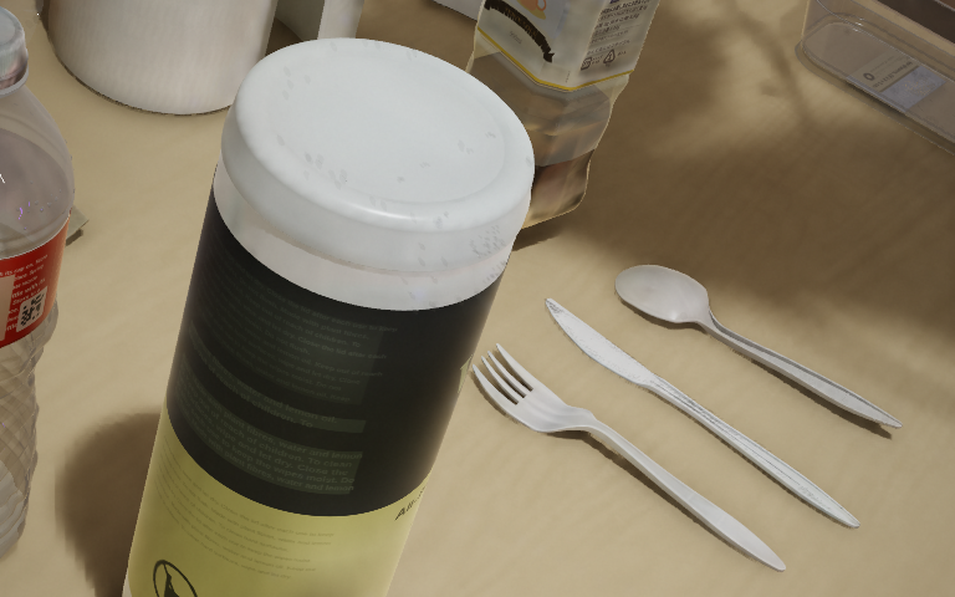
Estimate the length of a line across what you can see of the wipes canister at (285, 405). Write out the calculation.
True size ≈ 8.1 cm
Opposite edges: (170, 372), (438, 450)
Size in pixels = √((438 - 170)² + (450 - 372)²) = 279 px
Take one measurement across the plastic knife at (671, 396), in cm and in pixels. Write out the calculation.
True size ≈ 15.6 cm
Opposite edges: (552, 315), (859, 526)
Size in pixels = √((859 - 552)² + (526 - 315)²) = 373 px
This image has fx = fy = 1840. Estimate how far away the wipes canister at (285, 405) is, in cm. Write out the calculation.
Depth = focal length · true size / size in pixels = 1840 · 8.1 / 279 = 53.4 cm
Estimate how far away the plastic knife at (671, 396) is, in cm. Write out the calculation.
Depth = focal length · true size / size in pixels = 1840 · 15.6 / 373 = 77.0 cm
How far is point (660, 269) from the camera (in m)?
0.82
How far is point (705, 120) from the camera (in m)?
0.95
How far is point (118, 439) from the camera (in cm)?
67.5
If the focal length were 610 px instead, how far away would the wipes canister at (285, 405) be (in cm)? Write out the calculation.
Depth = focal length · true size / size in pixels = 610 · 8.1 / 279 = 17.7 cm
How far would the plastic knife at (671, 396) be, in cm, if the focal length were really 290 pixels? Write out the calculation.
Depth = focal length · true size / size in pixels = 290 · 15.6 / 373 = 12.1 cm
